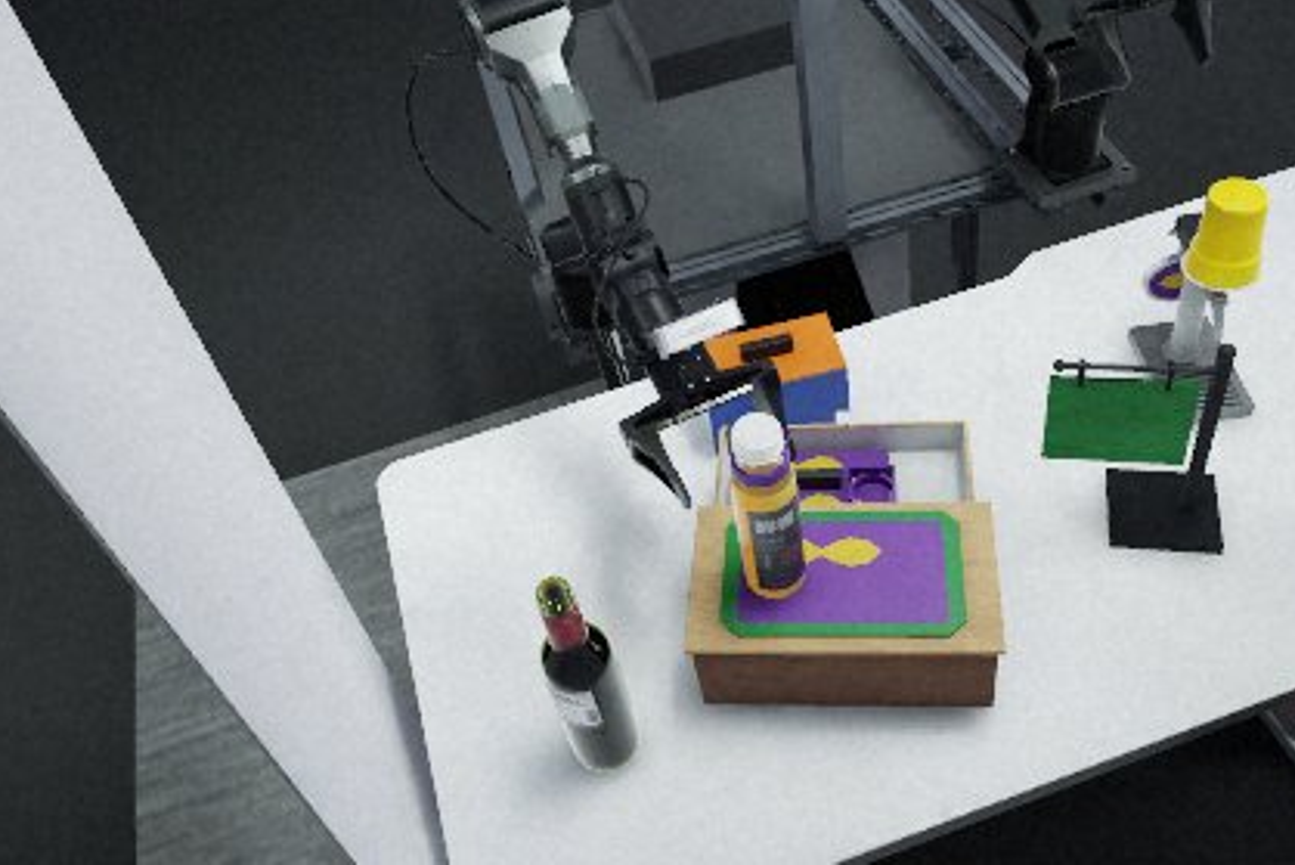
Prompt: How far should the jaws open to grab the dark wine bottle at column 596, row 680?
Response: ~6.0 centimeters

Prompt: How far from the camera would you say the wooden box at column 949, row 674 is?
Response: ~103.2 centimeters

